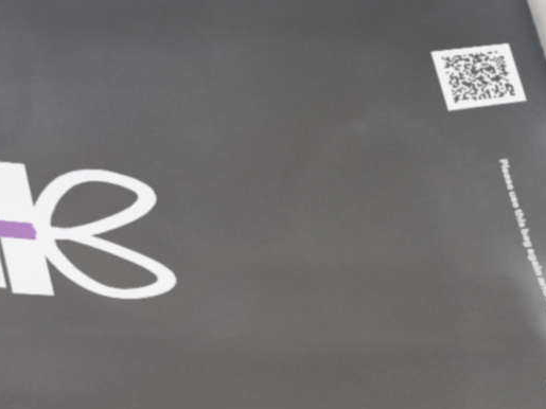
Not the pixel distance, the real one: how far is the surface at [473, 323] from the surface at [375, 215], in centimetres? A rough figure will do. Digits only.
6

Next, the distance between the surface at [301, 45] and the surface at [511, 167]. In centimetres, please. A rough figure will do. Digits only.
9

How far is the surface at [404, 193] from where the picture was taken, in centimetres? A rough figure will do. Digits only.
92

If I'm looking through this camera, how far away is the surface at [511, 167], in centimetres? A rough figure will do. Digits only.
95

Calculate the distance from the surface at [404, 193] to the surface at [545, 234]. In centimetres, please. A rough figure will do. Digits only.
5

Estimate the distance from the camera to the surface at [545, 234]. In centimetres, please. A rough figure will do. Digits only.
93

